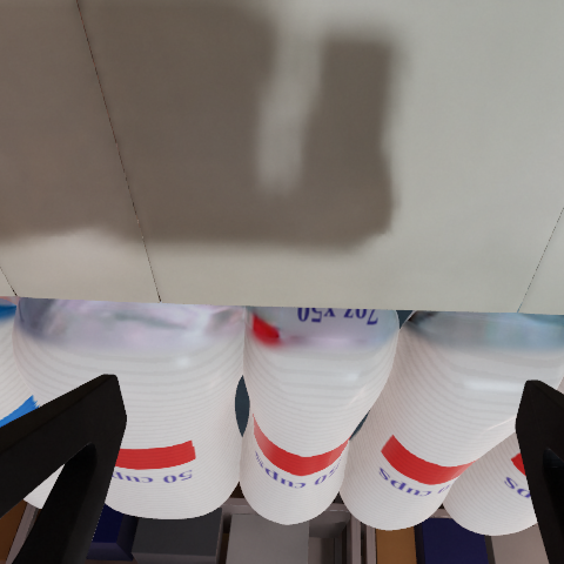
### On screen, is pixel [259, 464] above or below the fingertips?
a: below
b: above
a

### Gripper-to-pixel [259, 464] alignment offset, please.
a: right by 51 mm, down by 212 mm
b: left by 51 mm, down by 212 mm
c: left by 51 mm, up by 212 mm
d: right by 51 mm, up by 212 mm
b

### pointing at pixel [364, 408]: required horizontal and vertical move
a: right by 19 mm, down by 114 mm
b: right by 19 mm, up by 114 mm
a

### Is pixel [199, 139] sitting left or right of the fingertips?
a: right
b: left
b

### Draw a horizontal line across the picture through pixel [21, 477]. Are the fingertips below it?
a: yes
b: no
b

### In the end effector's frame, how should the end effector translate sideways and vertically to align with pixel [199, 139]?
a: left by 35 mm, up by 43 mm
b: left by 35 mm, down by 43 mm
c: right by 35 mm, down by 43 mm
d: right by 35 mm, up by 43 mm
a

